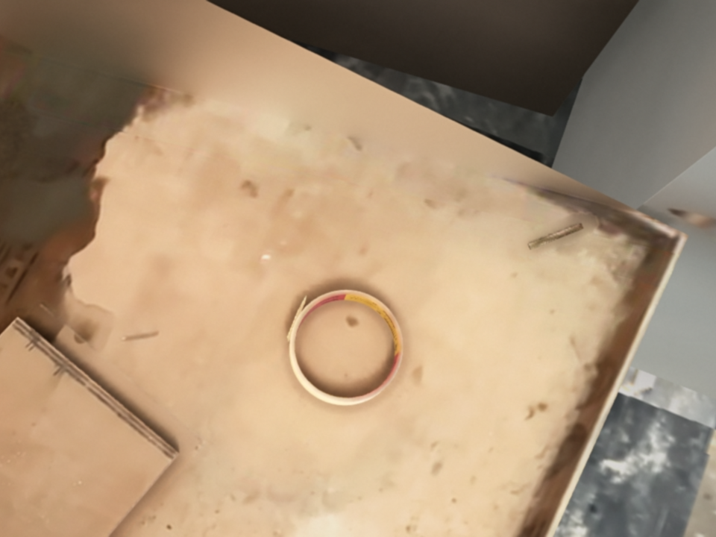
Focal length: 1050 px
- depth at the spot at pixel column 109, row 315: 81.1 centimetres
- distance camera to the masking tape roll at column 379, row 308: 81.0 centimetres
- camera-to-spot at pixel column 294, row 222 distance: 83.8 centimetres
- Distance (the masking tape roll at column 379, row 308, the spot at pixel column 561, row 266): 15.7 centimetres
